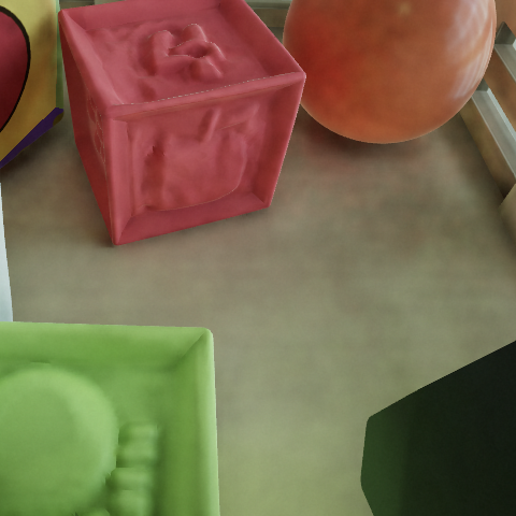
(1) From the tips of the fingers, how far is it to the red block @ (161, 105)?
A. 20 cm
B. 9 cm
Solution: B. 9 cm
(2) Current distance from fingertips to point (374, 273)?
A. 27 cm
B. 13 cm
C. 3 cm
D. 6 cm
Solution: B. 13 cm
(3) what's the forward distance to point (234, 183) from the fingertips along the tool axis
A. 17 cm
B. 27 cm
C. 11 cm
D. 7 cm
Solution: C. 11 cm
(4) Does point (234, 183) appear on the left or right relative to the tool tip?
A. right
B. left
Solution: A. right
